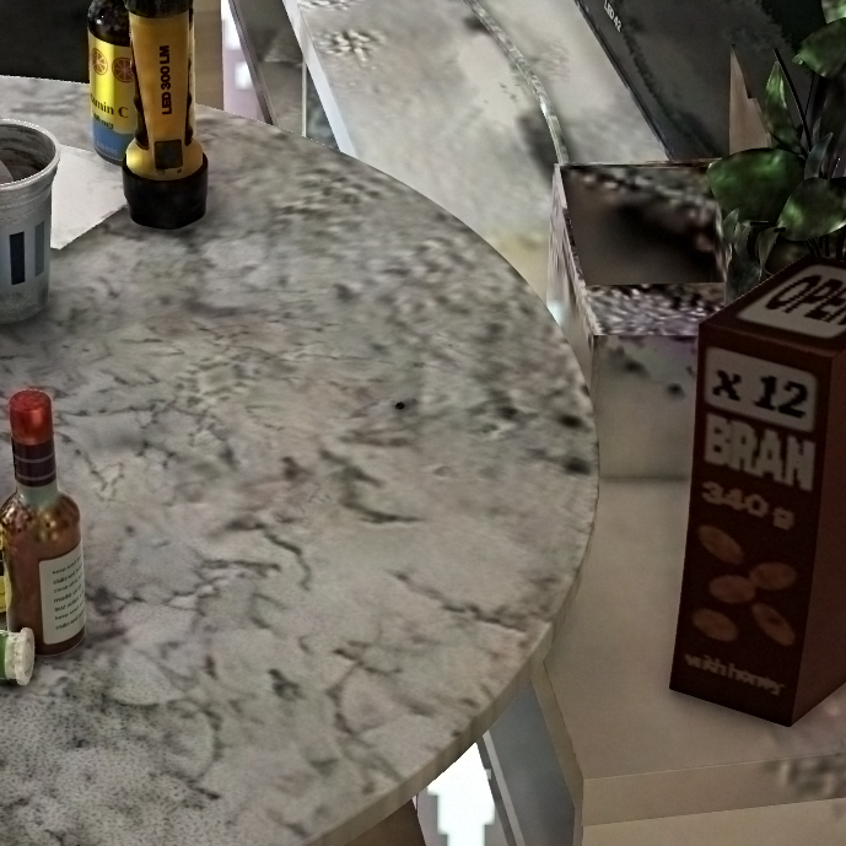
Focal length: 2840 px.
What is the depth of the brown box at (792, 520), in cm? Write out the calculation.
Physical size ~ 31.9 cm
Opposite edges: (770, 721), (823, 256)
Apparent size = sqrt((823 - 770)**2 + (721 - 256)**2) = 468 px
Depth = focal length * physical size / apparent size = 2840 * 31.9 / 468 = 193.6 cm
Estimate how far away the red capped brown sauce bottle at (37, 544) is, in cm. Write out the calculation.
Physical size ~ 4.8 cm
Opposite edges: (2, 547), (81, 541)
Apparent size = sqrt((81 - 2)**2 + (547 - 541)**2) = 79 px
Depth = focal length * physical size / apparent size = 2840 * 4.8 / 79 = 172.6 cm
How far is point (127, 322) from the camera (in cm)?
207.6
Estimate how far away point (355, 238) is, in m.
2.174
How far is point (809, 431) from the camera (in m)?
1.788
